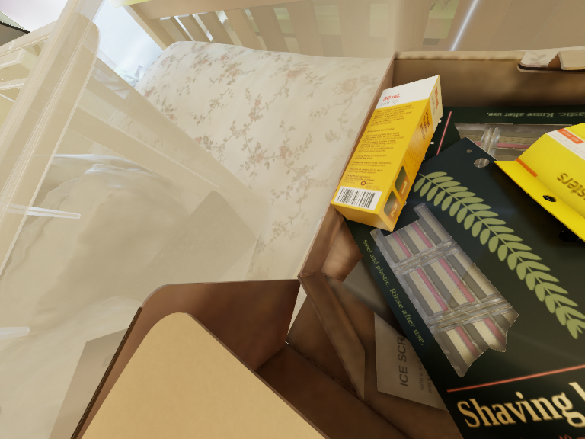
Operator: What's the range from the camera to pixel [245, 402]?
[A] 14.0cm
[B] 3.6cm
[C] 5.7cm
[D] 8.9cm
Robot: C
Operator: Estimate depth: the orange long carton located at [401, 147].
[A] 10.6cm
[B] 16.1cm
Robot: B
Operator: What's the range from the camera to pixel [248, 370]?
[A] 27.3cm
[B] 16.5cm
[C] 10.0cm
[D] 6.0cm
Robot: D
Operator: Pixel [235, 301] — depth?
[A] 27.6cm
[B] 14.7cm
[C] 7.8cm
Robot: B
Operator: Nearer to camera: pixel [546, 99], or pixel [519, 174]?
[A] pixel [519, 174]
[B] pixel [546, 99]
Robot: A
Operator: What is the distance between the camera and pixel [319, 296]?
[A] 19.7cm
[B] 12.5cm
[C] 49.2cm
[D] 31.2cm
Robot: A
